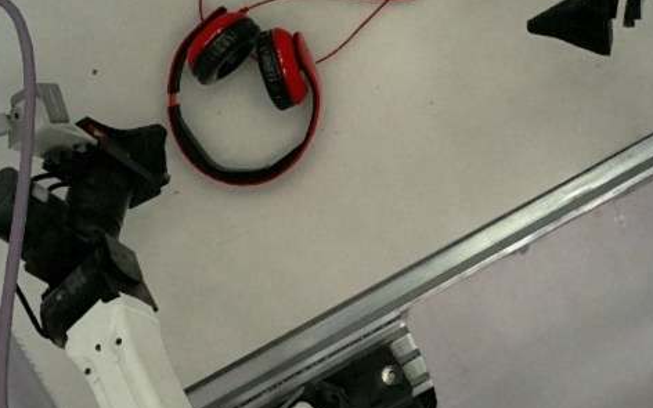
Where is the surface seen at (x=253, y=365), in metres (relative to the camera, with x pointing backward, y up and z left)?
(-1.051, -0.196, 0.087)

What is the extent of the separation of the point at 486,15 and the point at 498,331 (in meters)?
0.37

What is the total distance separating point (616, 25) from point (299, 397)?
0.55 meters

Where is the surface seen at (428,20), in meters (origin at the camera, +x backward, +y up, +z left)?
(-0.987, 0.214, -0.118)

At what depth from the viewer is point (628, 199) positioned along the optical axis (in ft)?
3.21

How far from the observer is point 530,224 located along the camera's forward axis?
3.308 ft

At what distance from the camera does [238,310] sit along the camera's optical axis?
103.2 cm

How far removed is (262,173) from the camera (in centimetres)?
97.9

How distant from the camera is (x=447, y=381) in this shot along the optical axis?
3.320 ft

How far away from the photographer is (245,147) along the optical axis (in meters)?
1.02

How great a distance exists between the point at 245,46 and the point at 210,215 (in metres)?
0.20

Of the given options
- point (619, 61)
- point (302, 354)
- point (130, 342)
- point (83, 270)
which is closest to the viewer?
point (130, 342)

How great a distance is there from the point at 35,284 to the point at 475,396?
0.54 m

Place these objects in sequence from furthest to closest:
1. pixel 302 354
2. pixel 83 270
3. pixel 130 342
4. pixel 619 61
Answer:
pixel 302 354 → pixel 619 61 → pixel 83 270 → pixel 130 342

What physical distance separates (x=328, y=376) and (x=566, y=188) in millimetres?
358

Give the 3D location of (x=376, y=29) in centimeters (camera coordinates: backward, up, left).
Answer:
(-99.4, 20.3, -5.9)

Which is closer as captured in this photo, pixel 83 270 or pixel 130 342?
pixel 130 342

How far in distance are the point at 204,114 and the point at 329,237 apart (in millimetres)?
207

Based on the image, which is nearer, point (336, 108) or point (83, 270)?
point (83, 270)

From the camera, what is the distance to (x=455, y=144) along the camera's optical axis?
3.261 feet

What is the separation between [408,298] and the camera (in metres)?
1.03

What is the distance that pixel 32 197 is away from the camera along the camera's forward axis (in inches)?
29.43

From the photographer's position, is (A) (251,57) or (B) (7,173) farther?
(A) (251,57)
